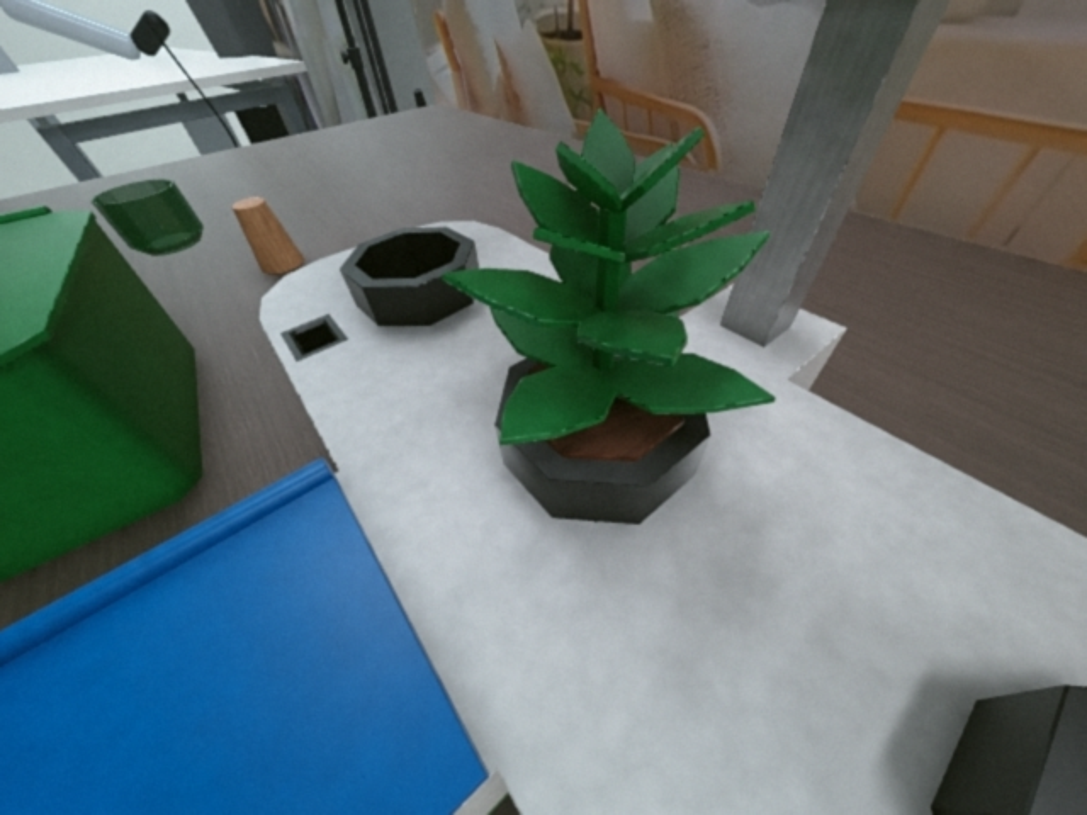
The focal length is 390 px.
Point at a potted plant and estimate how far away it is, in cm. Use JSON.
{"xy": [625, 404], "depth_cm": 8.6}
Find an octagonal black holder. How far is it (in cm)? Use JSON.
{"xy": [415, 289], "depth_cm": 13.0}
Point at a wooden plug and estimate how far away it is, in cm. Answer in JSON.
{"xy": [260, 223], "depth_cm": 28.8}
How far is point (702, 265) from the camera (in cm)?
6.9
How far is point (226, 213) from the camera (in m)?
0.411
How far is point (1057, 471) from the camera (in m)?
0.159
